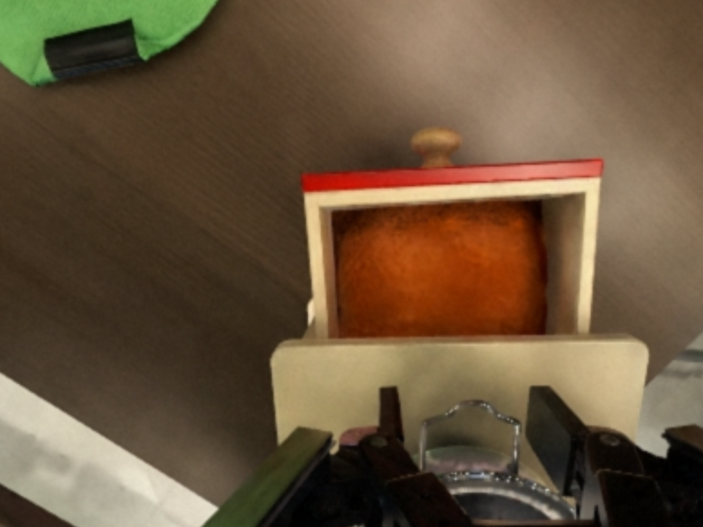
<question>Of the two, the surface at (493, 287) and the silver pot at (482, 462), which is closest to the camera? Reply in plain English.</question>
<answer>the silver pot at (482, 462)</answer>
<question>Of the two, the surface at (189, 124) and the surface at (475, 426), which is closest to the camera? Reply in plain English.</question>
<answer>the surface at (475, 426)</answer>
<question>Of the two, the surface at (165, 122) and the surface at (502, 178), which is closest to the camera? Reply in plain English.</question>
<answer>the surface at (502, 178)</answer>
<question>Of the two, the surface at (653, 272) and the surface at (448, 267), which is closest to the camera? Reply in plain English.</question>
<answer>the surface at (448, 267)</answer>
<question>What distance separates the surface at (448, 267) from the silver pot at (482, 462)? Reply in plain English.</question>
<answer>Close to 0.085m.</answer>
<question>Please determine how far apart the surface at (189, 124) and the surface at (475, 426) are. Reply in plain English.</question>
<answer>Looks like 0.223m.</answer>
